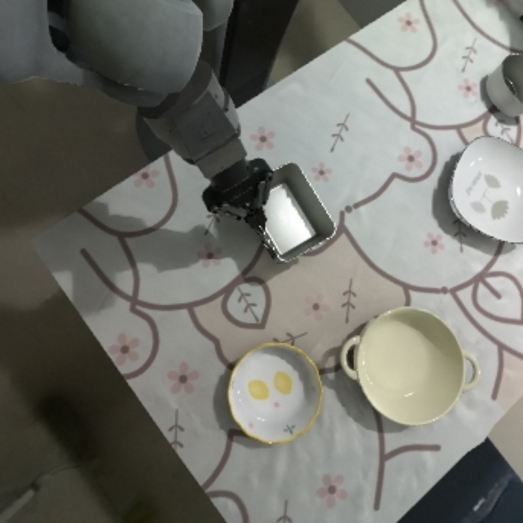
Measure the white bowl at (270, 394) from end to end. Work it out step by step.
Real size ≈ 14.4 cm
Edge pixels: (227, 393), (321, 393)
Apparent size = 321 - 227 = 94 px
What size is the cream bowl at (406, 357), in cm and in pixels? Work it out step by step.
Real size ≈ 18.2 cm
Edge pixels: (370, 320), (449, 411)
Apparent size = √((449 - 370)² + (411 - 320)²) = 121 px
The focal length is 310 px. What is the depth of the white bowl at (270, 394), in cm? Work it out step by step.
Distance = focal length × real size / apparent size = 310 × 14.4 / 94 = 47.5 cm
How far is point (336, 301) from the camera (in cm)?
53.5
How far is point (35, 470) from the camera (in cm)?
111.5
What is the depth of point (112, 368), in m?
1.185
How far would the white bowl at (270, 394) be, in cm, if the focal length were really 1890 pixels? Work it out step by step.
Distance = focal length × real size / apparent size = 1890 × 14.4 / 94 = 289.5 cm
